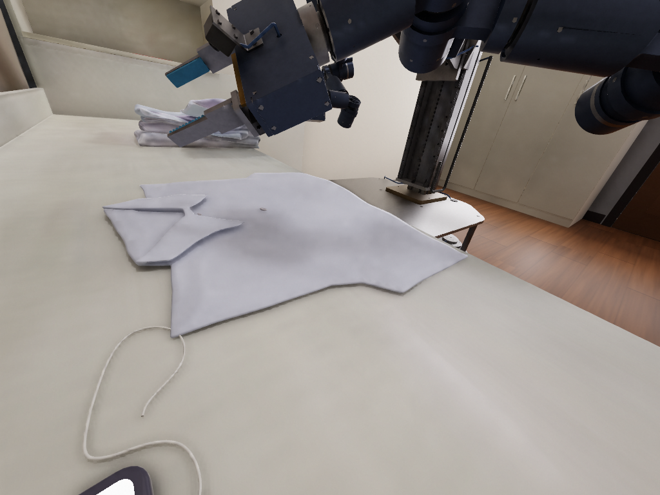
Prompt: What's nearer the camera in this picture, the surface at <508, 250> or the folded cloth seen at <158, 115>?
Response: the folded cloth seen at <158, 115>

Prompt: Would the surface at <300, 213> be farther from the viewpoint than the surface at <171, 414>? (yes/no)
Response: yes

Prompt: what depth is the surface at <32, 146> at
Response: 58.5 cm

